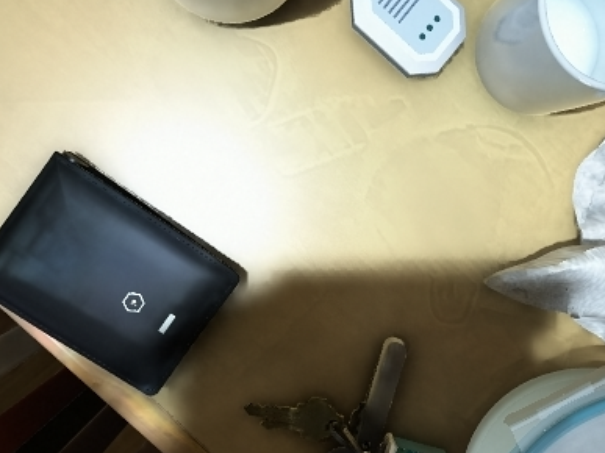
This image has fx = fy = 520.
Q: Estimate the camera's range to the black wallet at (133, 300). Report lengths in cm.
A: about 28.3 cm
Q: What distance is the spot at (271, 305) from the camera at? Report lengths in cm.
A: about 30.3 cm
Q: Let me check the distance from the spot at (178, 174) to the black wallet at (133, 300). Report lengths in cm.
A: about 7.3 cm
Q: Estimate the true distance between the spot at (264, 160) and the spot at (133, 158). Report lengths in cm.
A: about 7.1 cm
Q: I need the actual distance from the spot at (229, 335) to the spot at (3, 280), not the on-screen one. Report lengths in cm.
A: about 11.9 cm
